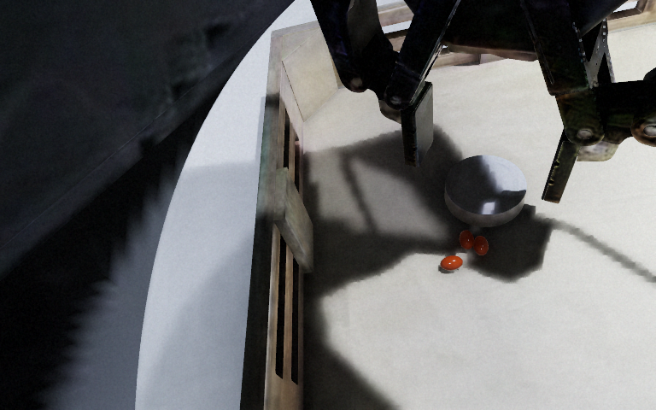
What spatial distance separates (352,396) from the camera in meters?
0.179

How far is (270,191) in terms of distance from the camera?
0.191 m

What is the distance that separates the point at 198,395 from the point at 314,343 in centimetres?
6.0

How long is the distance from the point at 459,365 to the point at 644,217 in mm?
113

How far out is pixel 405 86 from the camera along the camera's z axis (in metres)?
0.171

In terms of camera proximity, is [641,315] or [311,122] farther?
[311,122]

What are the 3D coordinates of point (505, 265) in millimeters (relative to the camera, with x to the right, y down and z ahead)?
(84, 28, 198)

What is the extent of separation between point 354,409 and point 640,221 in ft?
0.515

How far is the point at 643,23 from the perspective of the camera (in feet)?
0.884

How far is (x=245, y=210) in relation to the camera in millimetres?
257

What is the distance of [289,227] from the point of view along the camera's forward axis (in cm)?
18.5

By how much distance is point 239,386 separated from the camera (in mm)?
195

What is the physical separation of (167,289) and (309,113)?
0.476ft

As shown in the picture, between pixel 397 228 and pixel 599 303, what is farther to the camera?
pixel 397 228

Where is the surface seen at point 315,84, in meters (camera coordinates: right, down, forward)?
(-0.008, -0.080, 0.281)

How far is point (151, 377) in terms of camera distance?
0.679 ft

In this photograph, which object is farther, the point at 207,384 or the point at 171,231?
the point at 171,231
